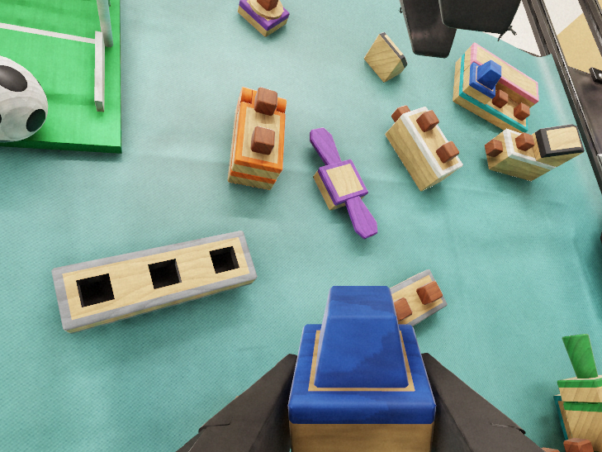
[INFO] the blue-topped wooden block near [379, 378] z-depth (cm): 8.1
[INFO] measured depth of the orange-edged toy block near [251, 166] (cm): 25.5
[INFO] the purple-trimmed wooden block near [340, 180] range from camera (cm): 28.9
